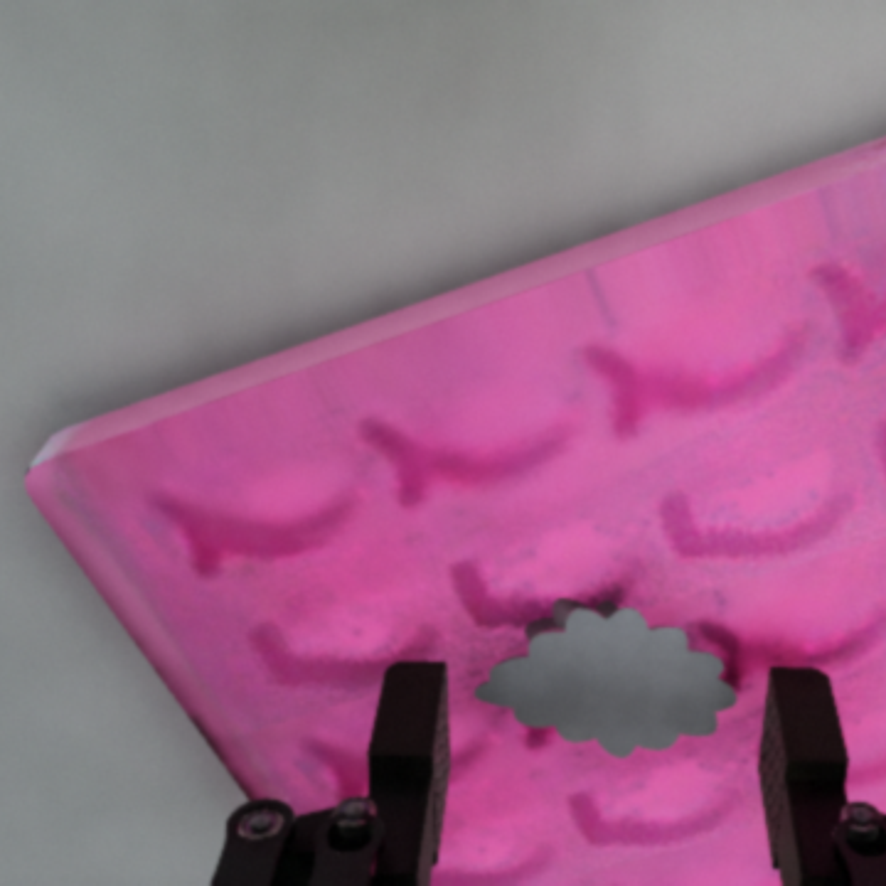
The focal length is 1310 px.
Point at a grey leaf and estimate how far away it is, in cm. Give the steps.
Pixel: (601, 668)
Edge pixels: (529, 645), (718, 725)
Span in pixels = sqrt((718 - 529)^2 + (725 - 645)^2) = 205 px
Actual span: about 3.0 cm
Depth = focal length * actual span / span in pixels = 1310 * 3.0 / 205 = 19.2 cm
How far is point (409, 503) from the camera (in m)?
0.173
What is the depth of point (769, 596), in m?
0.182
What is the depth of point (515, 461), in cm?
17.1
